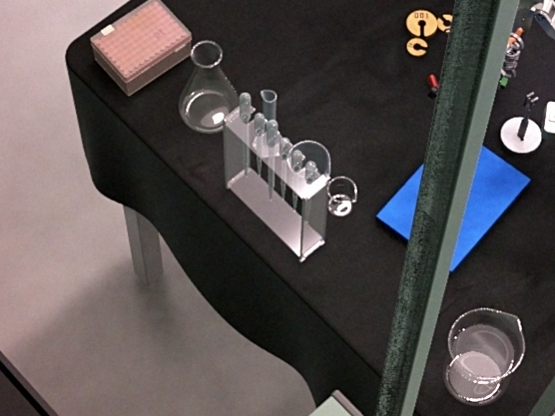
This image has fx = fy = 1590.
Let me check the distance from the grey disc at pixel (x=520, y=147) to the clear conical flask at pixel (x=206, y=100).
The straight-line distance between the grey disc at pixel (x=520, y=147) and the clear conical flask at pixel (x=206, y=100) is 0.43 meters.
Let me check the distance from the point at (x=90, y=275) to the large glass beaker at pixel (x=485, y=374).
The straight-line distance between the point at (x=90, y=275) and the large glass beaker at pixel (x=485, y=374) is 1.14 meters.
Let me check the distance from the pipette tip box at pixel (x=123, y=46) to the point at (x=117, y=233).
The straight-line distance between the pipette tip box at pixel (x=123, y=46) and the point at (x=117, y=233) is 0.81 meters.
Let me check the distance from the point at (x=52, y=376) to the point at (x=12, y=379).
The straight-line distance between the point at (x=52, y=376) and the point at (x=12, y=379) is 0.08 meters.
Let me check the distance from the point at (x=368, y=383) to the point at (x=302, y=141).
The straight-line distance between the point at (x=368, y=383) and the point at (x=302, y=141) is 0.35 meters.
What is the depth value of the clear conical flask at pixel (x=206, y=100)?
The clear conical flask at pixel (x=206, y=100) lies at roughly 2.12 meters from the camera.
